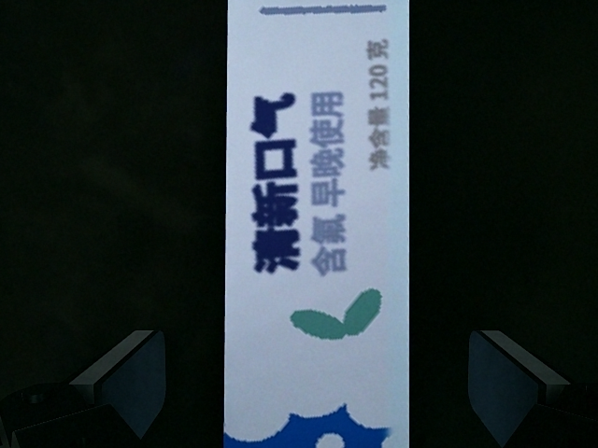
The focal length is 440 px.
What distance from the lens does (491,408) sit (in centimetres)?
10.8

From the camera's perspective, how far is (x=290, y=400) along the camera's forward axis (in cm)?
11.8

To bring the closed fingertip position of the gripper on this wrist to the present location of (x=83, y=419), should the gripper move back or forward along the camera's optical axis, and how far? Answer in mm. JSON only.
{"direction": "back", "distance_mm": 68}

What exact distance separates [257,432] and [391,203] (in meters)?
0.07

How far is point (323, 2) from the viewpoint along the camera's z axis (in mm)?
125

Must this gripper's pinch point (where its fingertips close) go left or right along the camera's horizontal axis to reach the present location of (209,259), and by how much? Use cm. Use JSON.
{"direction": "left", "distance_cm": 3.7}

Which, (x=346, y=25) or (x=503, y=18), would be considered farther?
(x=503, y=18)

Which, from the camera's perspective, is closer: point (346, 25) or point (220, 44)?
point (346, 25)

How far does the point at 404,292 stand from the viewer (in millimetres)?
119

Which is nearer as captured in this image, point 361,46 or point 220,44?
point 361,46

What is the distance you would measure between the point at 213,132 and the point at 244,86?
0.136ft

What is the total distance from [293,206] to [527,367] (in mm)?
67

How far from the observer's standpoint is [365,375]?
11.8 cm

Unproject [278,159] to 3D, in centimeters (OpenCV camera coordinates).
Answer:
(-0.5, -1.8, 12.2)

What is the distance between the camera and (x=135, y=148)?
16.2 centimetres

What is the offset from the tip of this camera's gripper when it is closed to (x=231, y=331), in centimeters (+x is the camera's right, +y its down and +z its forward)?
(-2.3, -1.0, -1.1)

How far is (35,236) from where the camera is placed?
0.16 meters

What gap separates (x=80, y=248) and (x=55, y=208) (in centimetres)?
1.7

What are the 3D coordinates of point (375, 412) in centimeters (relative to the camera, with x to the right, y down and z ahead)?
(2.0, 5.0, 11.7)

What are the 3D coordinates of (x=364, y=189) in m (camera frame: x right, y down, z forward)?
(0.018, -0.009, 0.121)

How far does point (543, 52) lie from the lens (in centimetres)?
16.1

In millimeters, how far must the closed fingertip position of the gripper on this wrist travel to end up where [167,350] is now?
58

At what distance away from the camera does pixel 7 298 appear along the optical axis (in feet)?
0.52

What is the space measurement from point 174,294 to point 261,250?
0.176ft

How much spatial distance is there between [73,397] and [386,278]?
77 mm
